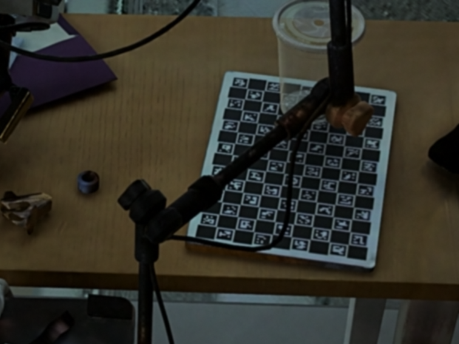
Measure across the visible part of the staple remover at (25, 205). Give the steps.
True span ≈ 4.6 cm
Opposite edges: (6, 191), (41, 216)
Span in pixels = sqrt((41 - 6)^2 + (216 - 191)^2) = 43 px
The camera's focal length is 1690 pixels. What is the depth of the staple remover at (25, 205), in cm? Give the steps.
Depth = focal length * true span / span in pixels = 1690 * 4.6 / 43 = 180.8 cm
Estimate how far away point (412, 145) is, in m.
1.884
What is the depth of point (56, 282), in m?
1.770
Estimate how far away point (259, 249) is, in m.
1.482
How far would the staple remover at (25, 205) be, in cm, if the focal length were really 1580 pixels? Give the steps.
Depth = focal length * true span / span in pixels = 1580 * 4.6 / 43 = 169.0 cm
